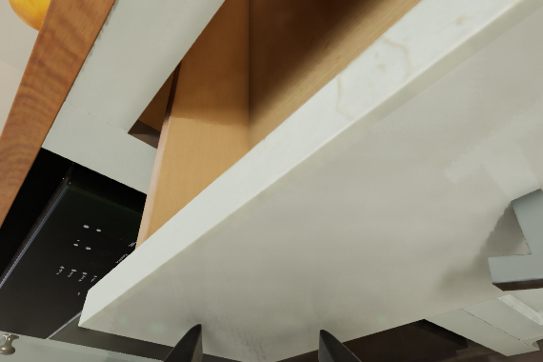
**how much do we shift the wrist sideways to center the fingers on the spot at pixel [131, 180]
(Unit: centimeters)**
10.7 centimeters left

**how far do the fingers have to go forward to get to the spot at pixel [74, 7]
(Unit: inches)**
2.3 inches

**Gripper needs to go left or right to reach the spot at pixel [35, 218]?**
left

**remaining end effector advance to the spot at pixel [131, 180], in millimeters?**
148 millimeters

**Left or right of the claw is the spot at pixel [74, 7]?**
left

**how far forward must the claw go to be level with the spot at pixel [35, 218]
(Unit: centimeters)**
23.7 centimeters

